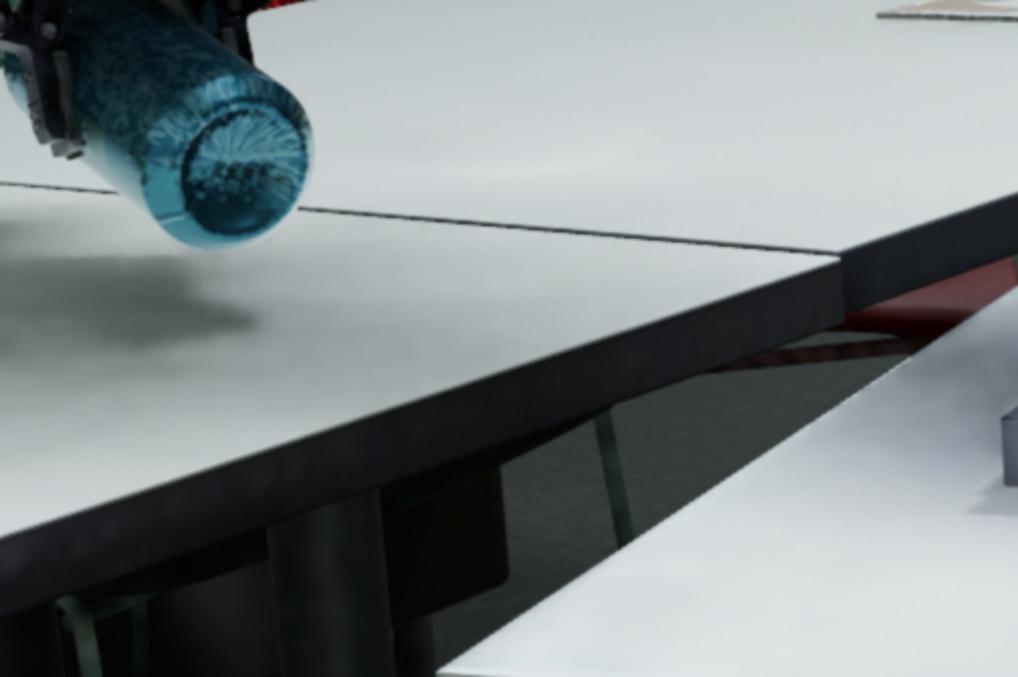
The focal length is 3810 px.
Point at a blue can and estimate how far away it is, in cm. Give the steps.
Pixel: (135, 80)
Edge pixels: (118, 191), (222, 43)
Size in pixels = √((222 − 118)² + (191 − 43)²) = 181 px
Physical size ≈ 6.4 cm
Distance from the camera = focal length × physical size ÷ size in pixels = 3810 × 6.4 ÷ 181 = 134.7 cm
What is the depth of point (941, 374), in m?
1.119
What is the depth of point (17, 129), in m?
1.844
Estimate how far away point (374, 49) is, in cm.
199.7
